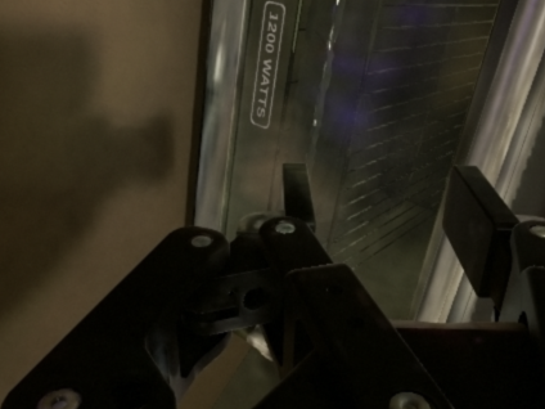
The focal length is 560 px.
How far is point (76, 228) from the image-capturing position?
44.7 cm

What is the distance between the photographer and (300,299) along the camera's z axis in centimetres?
9.7

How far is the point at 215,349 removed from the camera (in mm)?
123

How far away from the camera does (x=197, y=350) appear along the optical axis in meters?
0.12

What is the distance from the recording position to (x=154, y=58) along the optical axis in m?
0.44

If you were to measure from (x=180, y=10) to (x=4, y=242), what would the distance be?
0.722ft

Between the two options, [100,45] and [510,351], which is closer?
[510,351]

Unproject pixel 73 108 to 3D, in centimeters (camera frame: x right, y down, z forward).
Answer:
(-14.2, -6.9, 40.4)

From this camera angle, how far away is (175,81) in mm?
470

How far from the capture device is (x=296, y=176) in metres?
0.15

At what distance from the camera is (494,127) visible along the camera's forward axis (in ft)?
0.93

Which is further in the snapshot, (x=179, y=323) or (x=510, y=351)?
(x=179, y=323)

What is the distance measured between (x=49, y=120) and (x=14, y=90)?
0.110 feet

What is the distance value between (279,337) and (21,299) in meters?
0.36

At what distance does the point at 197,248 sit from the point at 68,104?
0.32 meters

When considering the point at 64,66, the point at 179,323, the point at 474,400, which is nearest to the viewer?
the point at 474,400

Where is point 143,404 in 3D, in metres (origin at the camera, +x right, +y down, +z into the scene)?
(-0.019, 0.029, 0.082)

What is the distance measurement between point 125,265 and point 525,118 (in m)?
0.35

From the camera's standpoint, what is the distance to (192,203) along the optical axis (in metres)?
0.55

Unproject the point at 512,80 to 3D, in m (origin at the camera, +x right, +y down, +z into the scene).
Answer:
(0.116, -0.060, 0.271)

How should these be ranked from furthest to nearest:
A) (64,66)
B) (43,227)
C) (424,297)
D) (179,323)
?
1. (43,227)
2. (64,66)
3. (424,297)
4. (179,323)

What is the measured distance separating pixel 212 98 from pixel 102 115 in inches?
3.51

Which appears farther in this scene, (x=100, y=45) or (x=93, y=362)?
(x=100, y=45)
